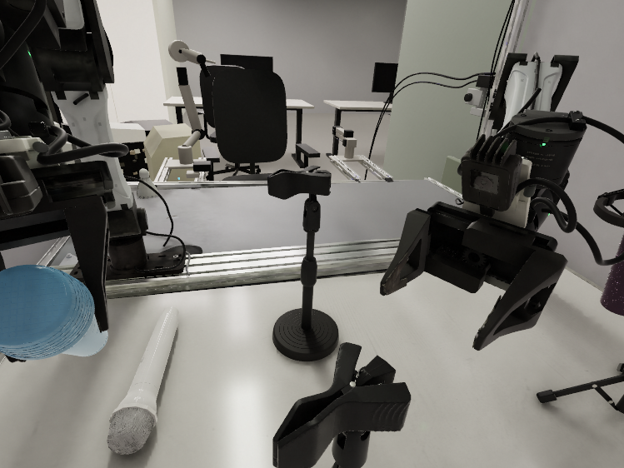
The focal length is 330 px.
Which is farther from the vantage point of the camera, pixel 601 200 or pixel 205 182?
pixel 205 182

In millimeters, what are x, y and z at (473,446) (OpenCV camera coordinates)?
(198, 260, 407)

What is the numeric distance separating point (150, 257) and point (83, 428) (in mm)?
347

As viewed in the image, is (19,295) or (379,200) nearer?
(19,295)

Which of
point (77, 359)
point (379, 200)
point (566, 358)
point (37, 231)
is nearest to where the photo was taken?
point (37, 231)

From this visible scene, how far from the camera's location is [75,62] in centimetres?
43.0

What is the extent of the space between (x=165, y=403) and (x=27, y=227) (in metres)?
0.314

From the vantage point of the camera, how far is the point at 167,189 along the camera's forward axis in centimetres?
111.3

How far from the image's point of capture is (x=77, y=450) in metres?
0.382

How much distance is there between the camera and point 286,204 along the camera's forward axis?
104.0 cm

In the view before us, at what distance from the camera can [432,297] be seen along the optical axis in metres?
0.667

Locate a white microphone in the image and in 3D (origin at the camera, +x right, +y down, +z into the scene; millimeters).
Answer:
(122, 429), at (-206, 212, 360)

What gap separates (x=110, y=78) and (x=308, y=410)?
0.503m

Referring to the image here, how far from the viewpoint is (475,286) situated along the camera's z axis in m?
0.298

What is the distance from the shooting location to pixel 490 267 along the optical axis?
30.3 cm

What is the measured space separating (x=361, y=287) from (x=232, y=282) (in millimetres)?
268

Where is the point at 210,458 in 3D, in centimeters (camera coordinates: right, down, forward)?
(-11.6, 25.7, 38.1)

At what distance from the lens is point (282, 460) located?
0.162 metres
